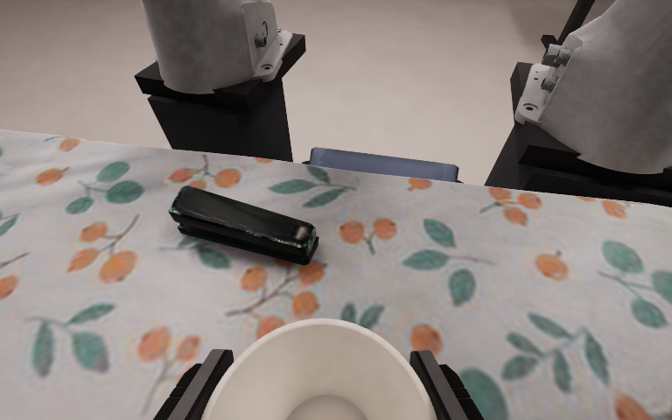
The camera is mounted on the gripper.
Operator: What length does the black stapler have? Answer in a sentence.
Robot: Measured end to end, the black stapler is approximately 11.8 cm.
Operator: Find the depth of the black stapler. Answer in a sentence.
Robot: Relative to the camera, the black stapler sits at a depth of 23.9 cm.
